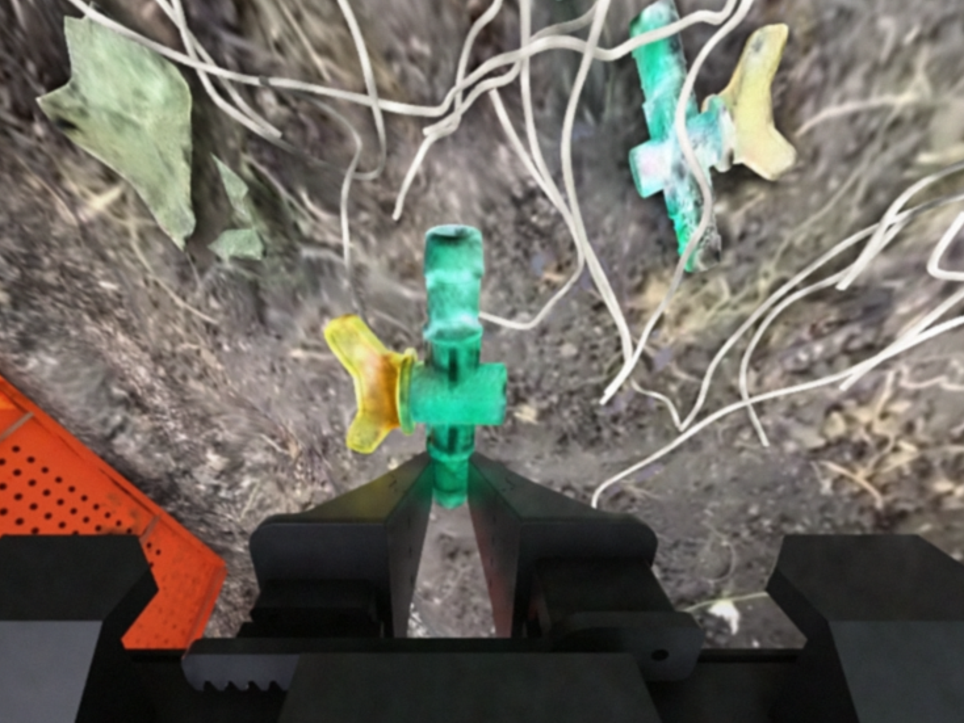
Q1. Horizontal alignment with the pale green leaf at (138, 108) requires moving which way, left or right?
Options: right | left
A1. left

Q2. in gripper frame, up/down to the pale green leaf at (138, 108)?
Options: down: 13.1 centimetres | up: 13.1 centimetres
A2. up: 13.1 centimetres

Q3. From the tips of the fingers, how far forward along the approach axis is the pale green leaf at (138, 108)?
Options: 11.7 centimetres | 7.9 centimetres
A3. 7.9 centimetres

